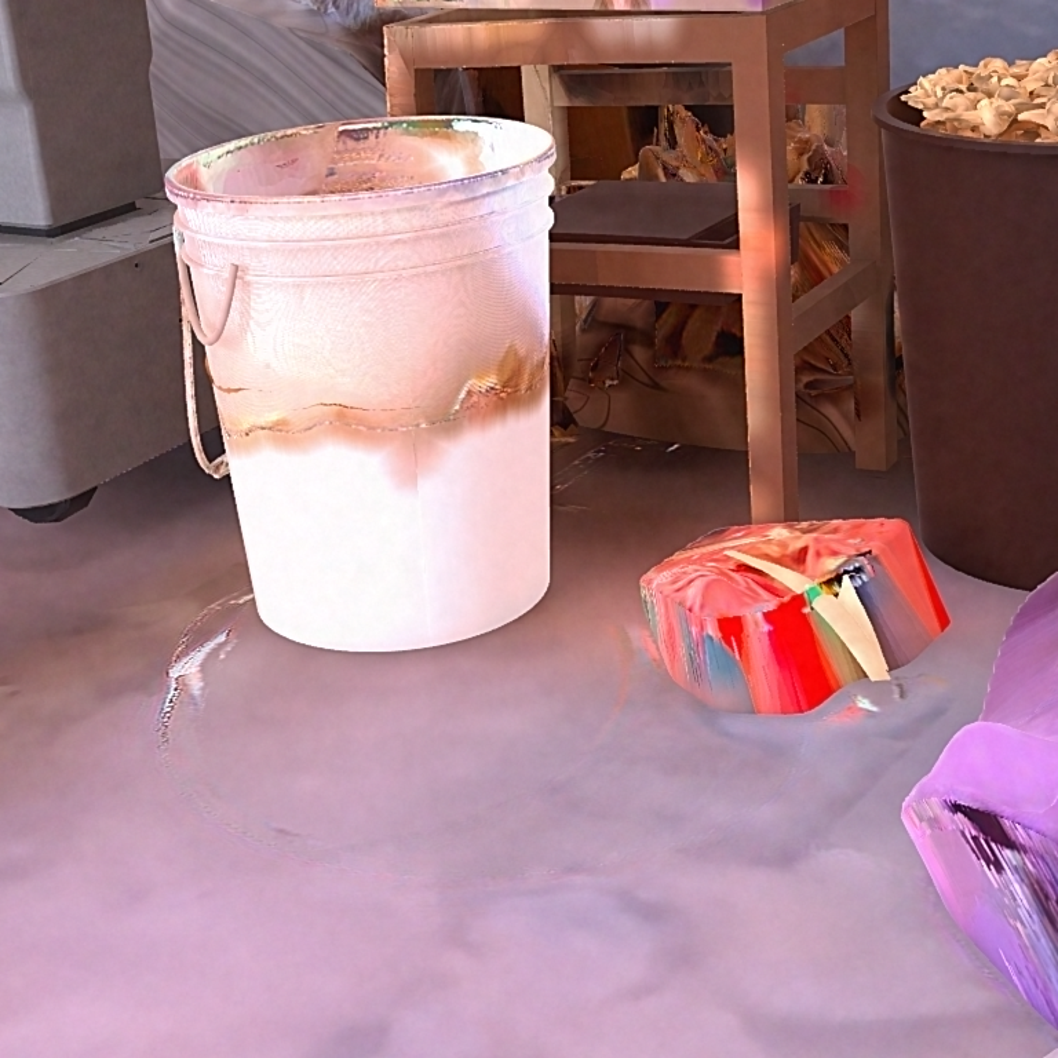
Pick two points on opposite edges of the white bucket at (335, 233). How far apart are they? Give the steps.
Actual size ≈ 45.1 cm
Edge pixels: (355, 119), (408, 650)
Size in pixels = √((408 - 355)² + (650 - 119)²) = 534 px
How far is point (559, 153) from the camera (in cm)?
185.3
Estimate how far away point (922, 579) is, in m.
1.468
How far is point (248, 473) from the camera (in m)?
1.493
